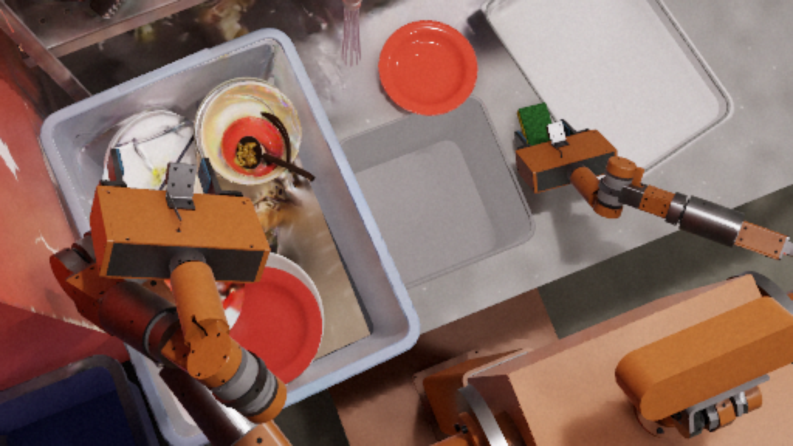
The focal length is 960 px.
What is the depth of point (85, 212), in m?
1.469
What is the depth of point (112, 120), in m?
1.550
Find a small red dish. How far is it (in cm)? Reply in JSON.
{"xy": [228, 149], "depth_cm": 158.6}
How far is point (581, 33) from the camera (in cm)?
192.2
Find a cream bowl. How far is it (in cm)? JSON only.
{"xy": [212, 133], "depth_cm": 157.7}
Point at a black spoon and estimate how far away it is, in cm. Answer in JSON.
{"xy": [247, 147], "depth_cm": 158.4}
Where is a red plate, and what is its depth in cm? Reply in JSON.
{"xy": [412, 70], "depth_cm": 183.8}
